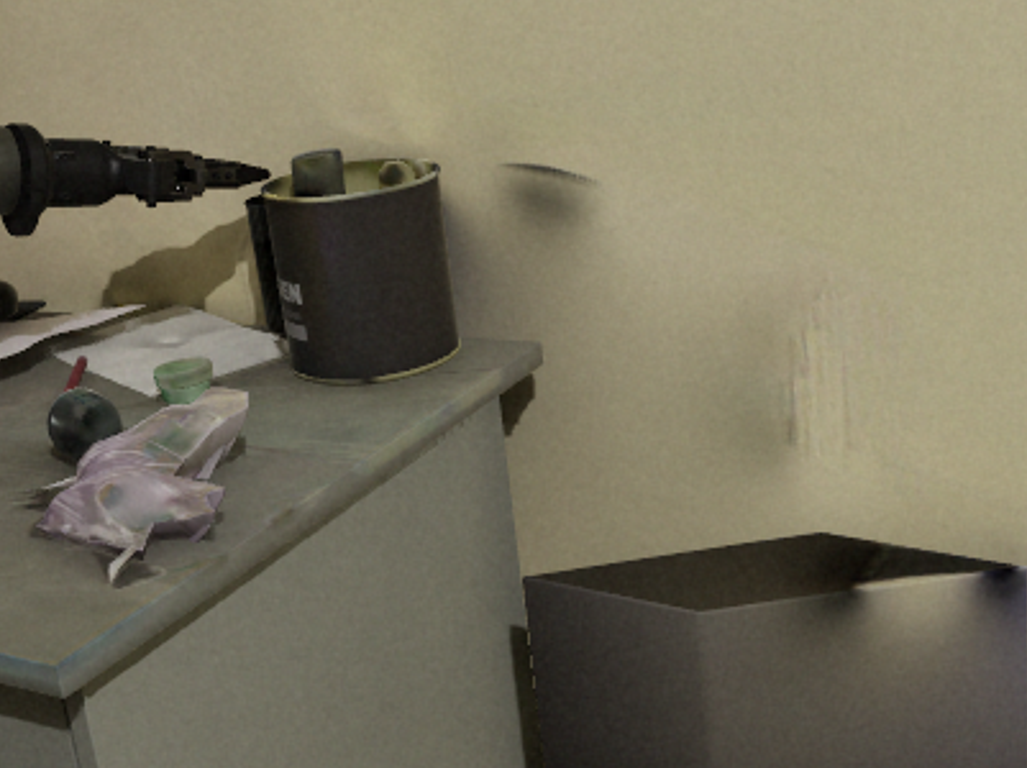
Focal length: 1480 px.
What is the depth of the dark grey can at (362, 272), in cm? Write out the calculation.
Physical size: about 12.2 cm
Endpoints: (279, 283), (447, 262)
Size in pixels = sqrt((447 - 279)^2 + (283 - 262)^2) = 169 px
Depth = focal length * physical size / size in pixels = 1480 * 12.2 / 169 = 106.8 cm
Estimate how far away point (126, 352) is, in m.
1.19
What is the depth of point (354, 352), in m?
1.05
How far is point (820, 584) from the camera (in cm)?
96.7
